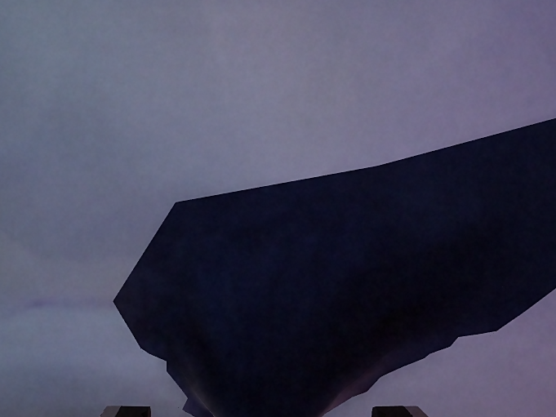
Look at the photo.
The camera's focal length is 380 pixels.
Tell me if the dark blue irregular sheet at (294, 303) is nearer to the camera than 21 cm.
Yes.
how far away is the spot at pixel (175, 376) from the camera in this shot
Approximately 17.6 cm.
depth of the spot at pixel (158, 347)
Approximately 17.2 cm.
